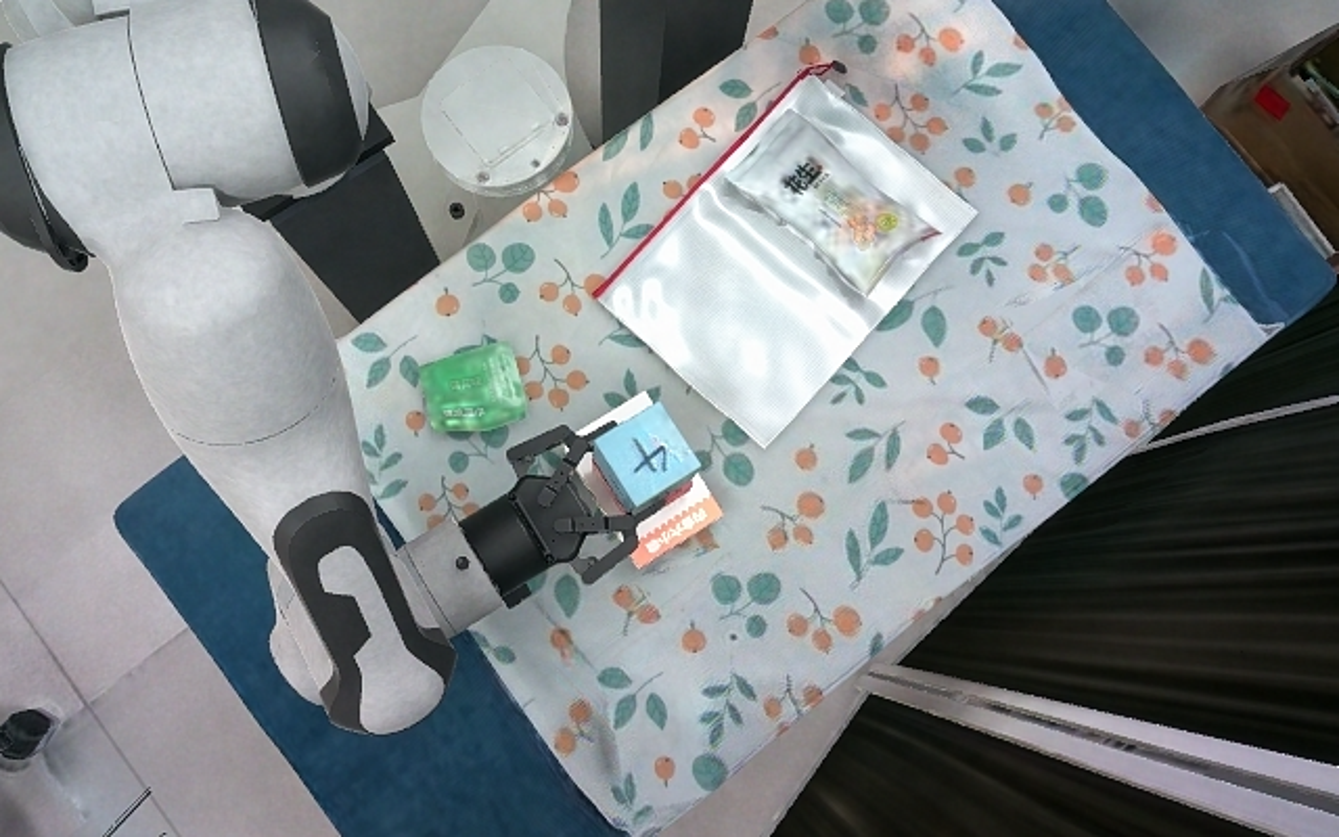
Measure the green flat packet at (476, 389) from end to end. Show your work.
Actual size ~ 9.7 cm
Edge pixels: (426, 402), (520, 379)
Apparent size = sqrt((520 - 426)**2 + (402 - 379)**2) = 97 px
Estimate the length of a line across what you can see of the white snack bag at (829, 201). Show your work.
Actual size ~ 19.3 cm
Edge pixels: (759, 142), (897, 259)
Apparent size = sqrt((897 - 759)**2 + (259 - 142)**2) = 181 px
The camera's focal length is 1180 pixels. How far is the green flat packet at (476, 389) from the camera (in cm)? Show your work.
Distance = focal length * actual size / apparent size = 1180 * 9.7 / 97 = 118.0 cm
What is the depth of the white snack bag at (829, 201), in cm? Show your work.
Distance = focal length * actual size / apparent size = 1180 * 19.3 / 181 = 125.8 cm
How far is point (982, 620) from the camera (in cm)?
165.6
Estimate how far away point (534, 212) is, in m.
1.245
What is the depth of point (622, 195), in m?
1.253
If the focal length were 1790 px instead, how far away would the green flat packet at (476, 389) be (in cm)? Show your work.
Distance = focal length * actual size / apparent size = 1790 * 9.7 / 97 = 179.0 cm
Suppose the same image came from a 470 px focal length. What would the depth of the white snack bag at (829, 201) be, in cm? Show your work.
Distance = focal length * actual size / apparent size = 470 * 19.3 / 181 = 50.1 cm
